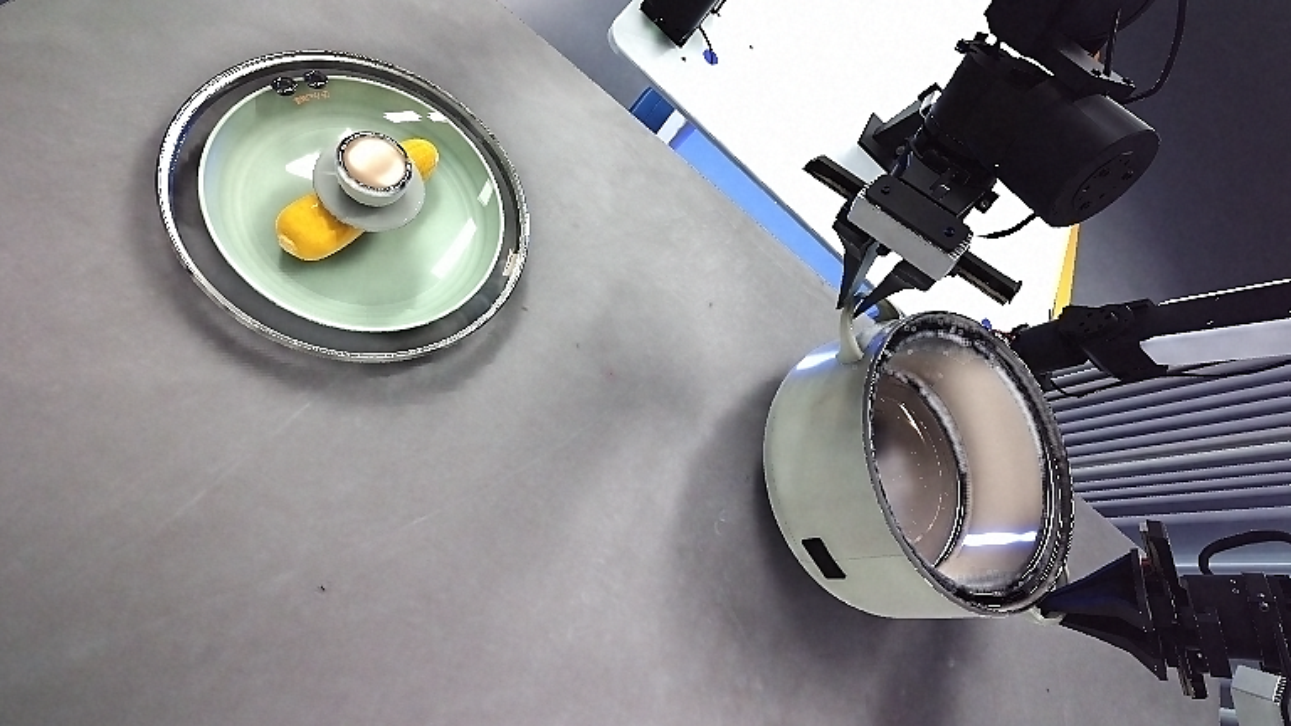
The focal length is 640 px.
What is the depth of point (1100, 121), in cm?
31.7
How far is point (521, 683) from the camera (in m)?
0.435
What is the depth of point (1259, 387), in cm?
155.1
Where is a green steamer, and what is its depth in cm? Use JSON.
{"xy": [890, 511], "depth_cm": 43.5}
